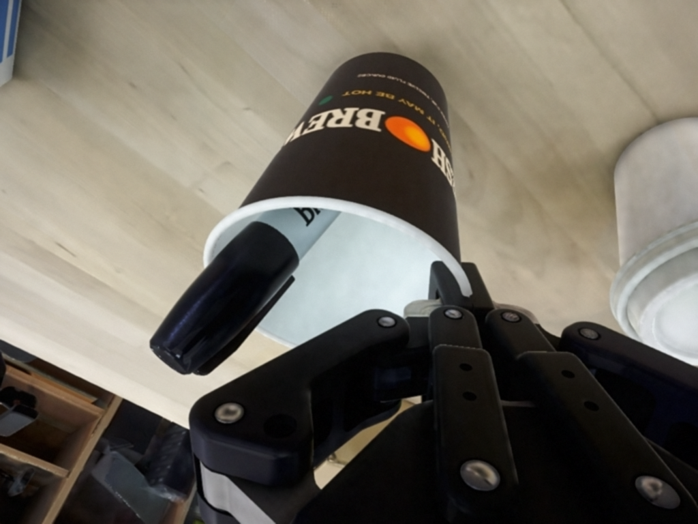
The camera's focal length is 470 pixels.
What's the distance from my viewpoint to the point at (5, 75)?
A: 86cm B: 40cm C: 58cm D: 27cm
Answer: D
The point at (206, 245) or the point at (487, 104), farther from camera?
A: the point at (206, 245) B: the point at (487, 104)
Answer: B
Say whether the point at (332, 28) is located less than 9.8cm from the camera that shot this.
A: No B: Yes
Answer: A
